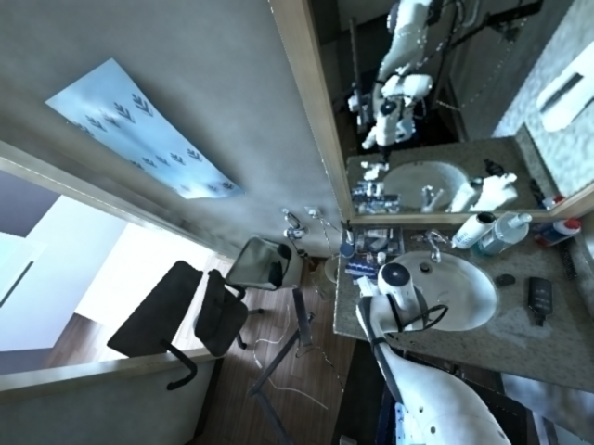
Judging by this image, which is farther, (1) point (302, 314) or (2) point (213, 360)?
(2) point (213, 360)

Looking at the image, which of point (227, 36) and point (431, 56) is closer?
point (431, 56)

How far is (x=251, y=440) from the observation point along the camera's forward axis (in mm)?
1479

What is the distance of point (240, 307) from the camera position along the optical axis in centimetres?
160.1

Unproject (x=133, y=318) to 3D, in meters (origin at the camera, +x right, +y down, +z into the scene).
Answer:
(-1.144, 0.671, 1.301)

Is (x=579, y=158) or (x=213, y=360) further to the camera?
(x=213, y=360)

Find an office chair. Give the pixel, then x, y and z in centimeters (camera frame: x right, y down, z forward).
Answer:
(149, 319), at (-109.5, 72.2, 138.6)

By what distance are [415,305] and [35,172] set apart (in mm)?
1632

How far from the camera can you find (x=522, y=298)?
724 millimetres

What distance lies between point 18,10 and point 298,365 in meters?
2.167

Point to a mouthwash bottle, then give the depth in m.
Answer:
(508, 227), 0.674 m

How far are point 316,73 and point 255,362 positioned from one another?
213.6 cm

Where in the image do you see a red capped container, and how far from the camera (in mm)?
(560, 230), 684 mm

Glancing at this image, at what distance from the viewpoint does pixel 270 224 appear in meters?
1.309

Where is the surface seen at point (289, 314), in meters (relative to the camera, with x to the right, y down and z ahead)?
(-0.076, 0.894, 1.804)

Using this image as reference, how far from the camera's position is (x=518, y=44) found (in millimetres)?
333

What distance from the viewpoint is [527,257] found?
77.2cm

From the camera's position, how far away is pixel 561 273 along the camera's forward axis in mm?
718

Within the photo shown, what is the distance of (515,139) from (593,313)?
710 mm

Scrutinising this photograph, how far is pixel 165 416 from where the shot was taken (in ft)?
4.418

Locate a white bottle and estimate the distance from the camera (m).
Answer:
(480,223), 0.682 m
